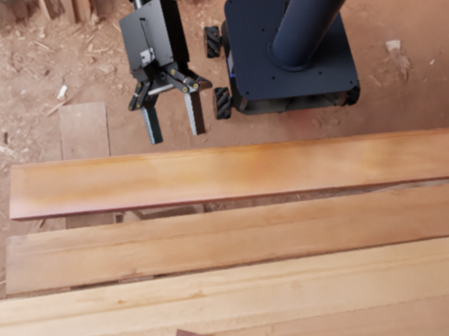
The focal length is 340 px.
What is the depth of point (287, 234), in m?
0.622
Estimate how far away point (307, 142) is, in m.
0.670
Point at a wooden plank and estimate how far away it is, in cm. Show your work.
Pixel: (426, 157)
Opposite edges: (341, 136), (345, 189)
Size in the image = sqrt((345 - 341)**2 + (189 - 136)**2) = 53 px
Physical size ~ 10.6 cm
Distance from the camera = focal length * physical size / size in the image = 340 * 10.6 / 53 = 68.0 cm
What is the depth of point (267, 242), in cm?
61.5
